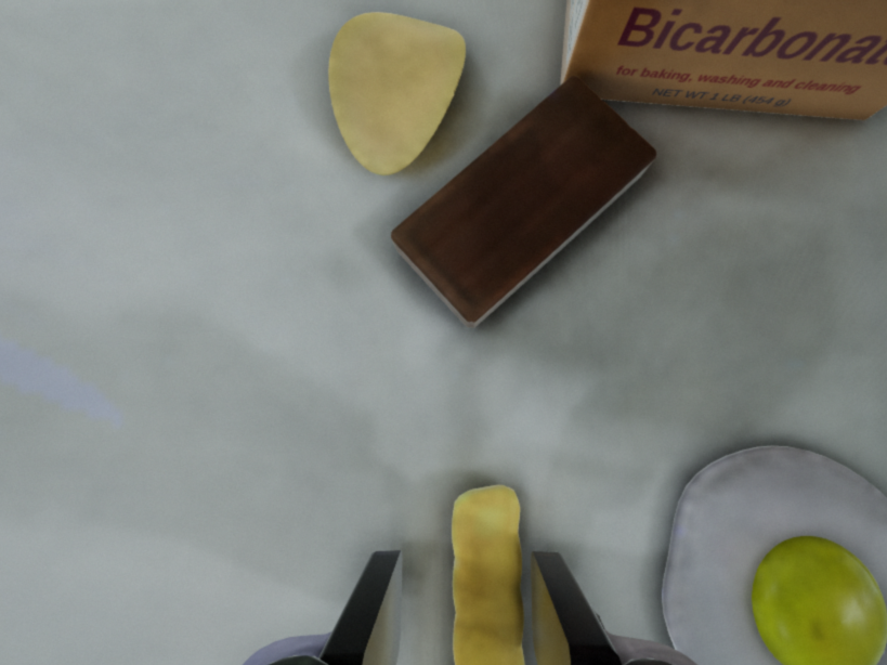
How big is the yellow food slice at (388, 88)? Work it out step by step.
True size: about 4.7 cm
Edge pixels: (367, 169), (408, 17)
Size in pixels = sqrt((408 - 367)^2 + (169 - 17)^2) = 157 px
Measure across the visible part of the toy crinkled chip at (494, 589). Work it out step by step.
True size: about 1.6 cm
Edge pixels: (452, 589), (520, 589)
Size in pixels = 520 - 452 = 68 px
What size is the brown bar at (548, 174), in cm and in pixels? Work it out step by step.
True size: about 6.8 cm
Edge pixels: (427, 284), (617, 113)
Size in pixels = sqrt((617 - 427)^2 + (284 - 113)^2) = 256 px
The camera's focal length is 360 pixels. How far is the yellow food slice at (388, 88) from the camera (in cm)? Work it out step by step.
Distance = focal length * true size / size in pixels = 360 * 4.7 / 157 = 10.8 cm
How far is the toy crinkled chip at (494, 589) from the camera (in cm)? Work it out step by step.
Distance = focal length * true size / size in pixels = 360 * 1.6 / 68 = 8.5 cm
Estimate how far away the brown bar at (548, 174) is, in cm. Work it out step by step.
Distance = focal length * true size / size in pixels = 360 * 6.8 / 256 = 9.6 cm
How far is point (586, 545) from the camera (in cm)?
9.3
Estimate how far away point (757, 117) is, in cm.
10.8
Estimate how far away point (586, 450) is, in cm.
9.6
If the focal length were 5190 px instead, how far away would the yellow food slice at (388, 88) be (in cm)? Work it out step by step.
Distance = focal length * true size / size in pixels = 5190 * 4.7 / 157 = 155.4 cm
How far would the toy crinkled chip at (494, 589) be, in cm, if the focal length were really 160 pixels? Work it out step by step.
Distance = focal length * true size / size in pixels = 160 * 1.6 / 68 = 3.8 cm
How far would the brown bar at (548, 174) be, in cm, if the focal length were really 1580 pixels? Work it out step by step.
Distance = focal length * true size / size in pixels = 1580 * 6.8 / 256 = 42.0 cm
